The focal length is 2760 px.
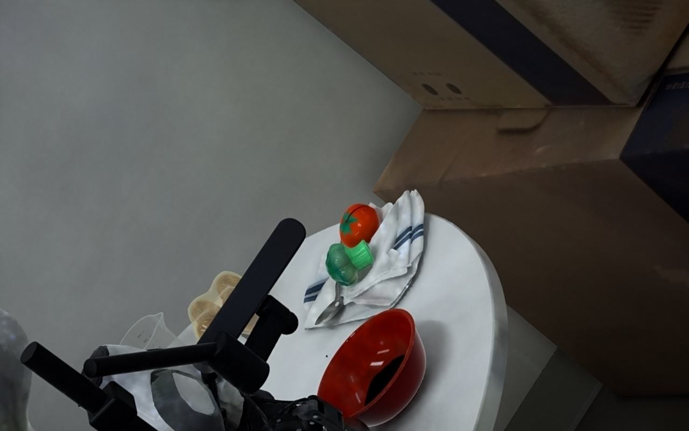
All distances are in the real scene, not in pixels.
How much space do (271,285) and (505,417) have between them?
5.582ft

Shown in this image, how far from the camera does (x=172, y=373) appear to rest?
2929 mm

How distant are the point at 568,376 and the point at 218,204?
2.233 feet

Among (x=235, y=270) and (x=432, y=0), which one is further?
(x=235, y=270)

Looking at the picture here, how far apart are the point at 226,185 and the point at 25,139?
1.068ft

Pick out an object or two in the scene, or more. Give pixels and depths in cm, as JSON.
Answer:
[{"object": "red bowl", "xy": [354, 376], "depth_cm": 332.6}, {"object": "spoon", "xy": [324, 318], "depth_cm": 350.7}]

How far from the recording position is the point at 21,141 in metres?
3.925

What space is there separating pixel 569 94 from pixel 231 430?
0.958 meters

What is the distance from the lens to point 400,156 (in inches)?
162.38

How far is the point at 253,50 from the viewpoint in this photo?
4.084 m

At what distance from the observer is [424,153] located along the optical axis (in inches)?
160.20

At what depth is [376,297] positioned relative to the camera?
341.7cm

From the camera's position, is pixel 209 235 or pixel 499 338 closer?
pixel 499 338

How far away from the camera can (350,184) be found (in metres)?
4.177

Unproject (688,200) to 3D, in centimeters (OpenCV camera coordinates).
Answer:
(45.5, -2.0, 364.9)

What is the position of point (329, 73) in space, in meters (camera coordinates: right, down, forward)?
(-0.023, -0.213, 4.145)

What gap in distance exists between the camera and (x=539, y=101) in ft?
12.630

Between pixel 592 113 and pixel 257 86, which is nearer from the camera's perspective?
pixel 592 113
